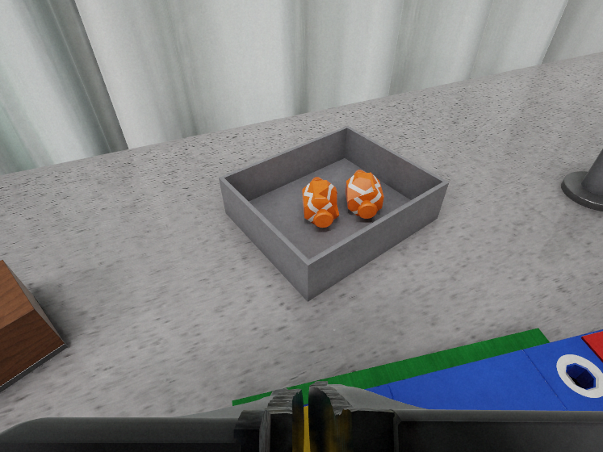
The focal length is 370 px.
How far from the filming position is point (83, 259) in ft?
0.821

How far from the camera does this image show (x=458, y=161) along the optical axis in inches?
13.16

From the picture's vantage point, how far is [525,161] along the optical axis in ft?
1.090

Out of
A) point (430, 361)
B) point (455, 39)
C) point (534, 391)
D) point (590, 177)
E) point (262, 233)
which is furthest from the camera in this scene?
point (455, 39)

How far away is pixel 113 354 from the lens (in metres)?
0.199

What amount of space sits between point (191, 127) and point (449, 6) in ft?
1.066

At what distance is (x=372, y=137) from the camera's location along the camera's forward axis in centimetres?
36.7

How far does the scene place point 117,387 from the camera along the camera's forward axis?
0.186 meters

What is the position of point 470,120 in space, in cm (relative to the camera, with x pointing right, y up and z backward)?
(18.0, 11.2, -39.0)

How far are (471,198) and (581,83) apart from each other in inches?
12.25

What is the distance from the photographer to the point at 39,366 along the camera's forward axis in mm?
194

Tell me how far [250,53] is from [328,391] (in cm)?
35.6

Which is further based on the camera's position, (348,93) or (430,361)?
(348,93)

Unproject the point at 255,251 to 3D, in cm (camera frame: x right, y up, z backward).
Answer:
(-3.2, -1.8, -25.4)

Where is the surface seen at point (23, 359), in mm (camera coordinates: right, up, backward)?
(-141, -68, -185)

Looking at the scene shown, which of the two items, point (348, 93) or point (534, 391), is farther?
point (348, 93)

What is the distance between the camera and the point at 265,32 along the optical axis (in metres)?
0.343

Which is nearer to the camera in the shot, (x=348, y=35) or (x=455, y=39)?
(x=348, y=35)

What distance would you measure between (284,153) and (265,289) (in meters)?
0.110

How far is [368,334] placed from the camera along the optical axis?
20.7 centimetres

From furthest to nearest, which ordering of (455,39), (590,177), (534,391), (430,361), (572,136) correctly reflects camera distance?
(455,39)
(572,136)
(590,177)
(430,361)
(534,391)

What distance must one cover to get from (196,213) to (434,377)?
8.39 inches

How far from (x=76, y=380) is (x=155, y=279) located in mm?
69
